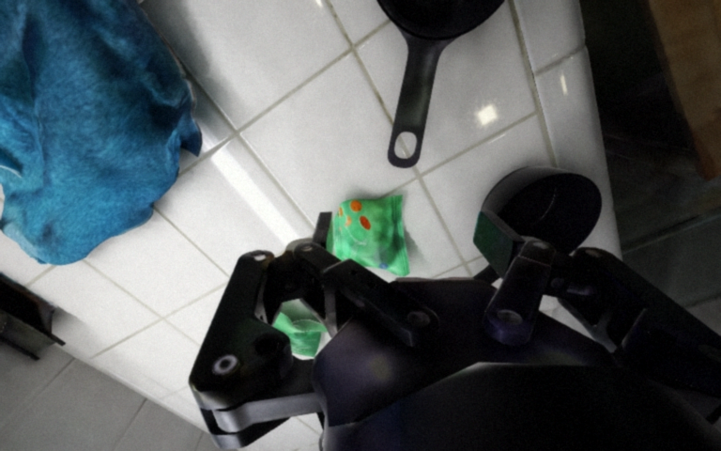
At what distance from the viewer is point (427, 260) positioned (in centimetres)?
28.4

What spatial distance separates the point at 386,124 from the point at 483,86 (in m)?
0.077

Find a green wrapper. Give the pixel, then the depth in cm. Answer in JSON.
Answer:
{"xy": [356, 240], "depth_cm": 24.3}

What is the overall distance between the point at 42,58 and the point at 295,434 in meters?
0.541

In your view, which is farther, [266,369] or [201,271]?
[201,271]

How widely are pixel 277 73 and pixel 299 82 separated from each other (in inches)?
0.64

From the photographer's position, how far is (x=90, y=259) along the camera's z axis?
0.281 metres

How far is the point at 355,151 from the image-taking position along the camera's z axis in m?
0.229

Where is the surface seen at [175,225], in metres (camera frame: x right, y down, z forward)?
(-0.178, 0.000, 0.263)

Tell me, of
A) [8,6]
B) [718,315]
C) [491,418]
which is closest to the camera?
[491,418]

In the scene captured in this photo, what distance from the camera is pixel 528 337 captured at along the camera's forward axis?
0.239ft

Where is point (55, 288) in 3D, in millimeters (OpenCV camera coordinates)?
(-334, 70, 300)

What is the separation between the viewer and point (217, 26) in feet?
0.615

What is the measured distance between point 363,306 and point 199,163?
219mm

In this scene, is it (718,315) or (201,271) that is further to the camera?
(718,315)

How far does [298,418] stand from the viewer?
43.2 cm

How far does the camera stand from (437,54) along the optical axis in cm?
15.6

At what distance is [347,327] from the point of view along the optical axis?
0.265 ft
